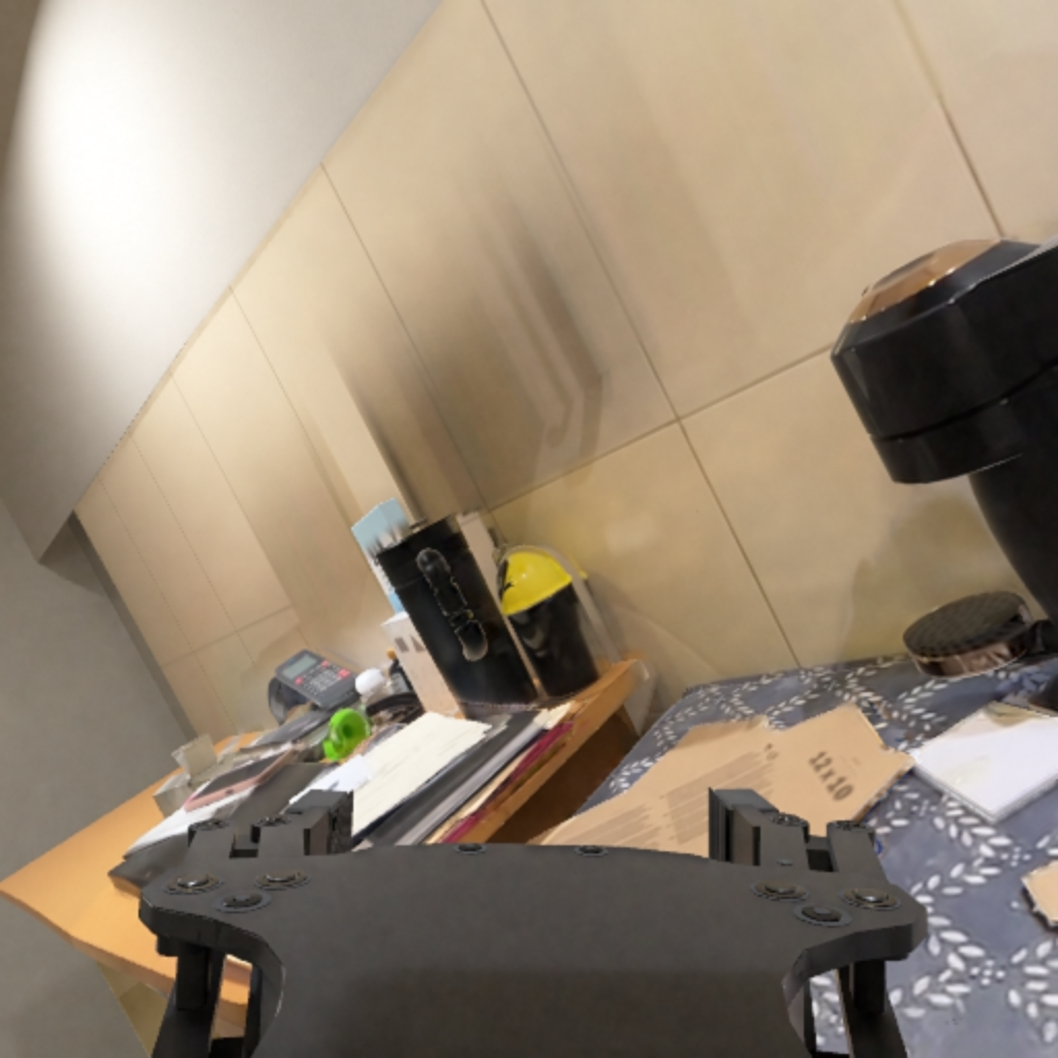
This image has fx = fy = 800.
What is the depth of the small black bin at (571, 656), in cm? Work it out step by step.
True span ≈ 10.5 cm
Edges: (540, 601), (583, 688)
Apparent span = √((583 - 540)² + (688 - 601)²) = 97 px
Distance = focal length · true span / apparent span = 800 · 10.5 / 97 = 86.6 cm
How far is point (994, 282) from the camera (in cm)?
43.5
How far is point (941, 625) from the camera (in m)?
0.586
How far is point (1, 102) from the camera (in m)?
1.415
